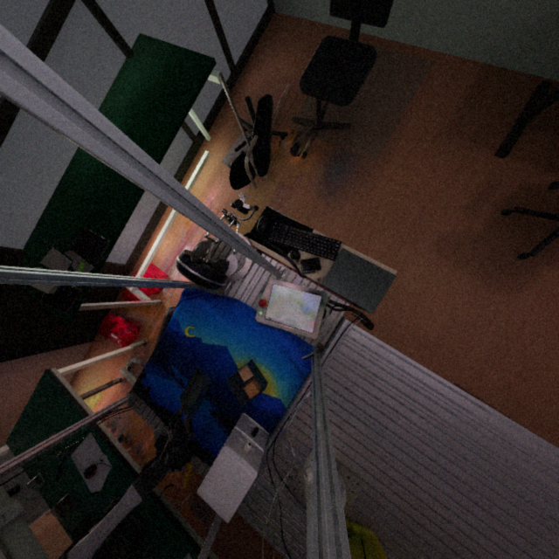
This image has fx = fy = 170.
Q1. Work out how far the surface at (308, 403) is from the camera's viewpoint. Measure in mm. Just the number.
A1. 776

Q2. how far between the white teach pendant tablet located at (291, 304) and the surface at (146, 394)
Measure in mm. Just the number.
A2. 1025

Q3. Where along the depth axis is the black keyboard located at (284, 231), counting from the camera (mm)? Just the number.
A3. 908

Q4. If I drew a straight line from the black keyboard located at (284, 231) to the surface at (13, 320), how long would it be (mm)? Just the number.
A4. 2281

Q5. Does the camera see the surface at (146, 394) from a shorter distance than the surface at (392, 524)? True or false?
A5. False.

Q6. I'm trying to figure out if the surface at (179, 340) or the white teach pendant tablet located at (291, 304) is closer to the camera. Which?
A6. white teach pendant tablet located at (291, 304)

